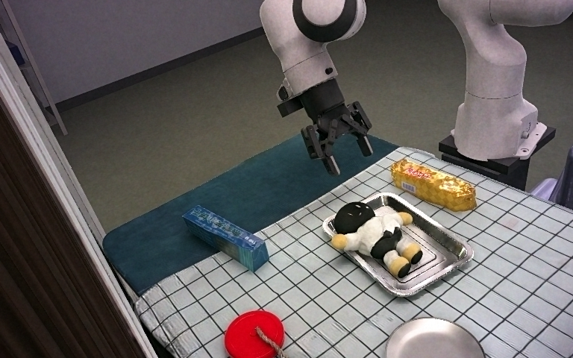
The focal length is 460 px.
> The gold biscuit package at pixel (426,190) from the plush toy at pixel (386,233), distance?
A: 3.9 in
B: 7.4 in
B
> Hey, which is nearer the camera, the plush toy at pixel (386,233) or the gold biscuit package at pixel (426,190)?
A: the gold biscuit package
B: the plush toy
B
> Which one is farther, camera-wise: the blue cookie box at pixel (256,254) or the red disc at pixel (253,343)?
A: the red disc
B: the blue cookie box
B
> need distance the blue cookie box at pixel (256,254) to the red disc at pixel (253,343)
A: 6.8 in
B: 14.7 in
A
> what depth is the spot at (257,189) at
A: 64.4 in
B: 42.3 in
B
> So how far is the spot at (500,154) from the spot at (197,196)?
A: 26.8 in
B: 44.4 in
A
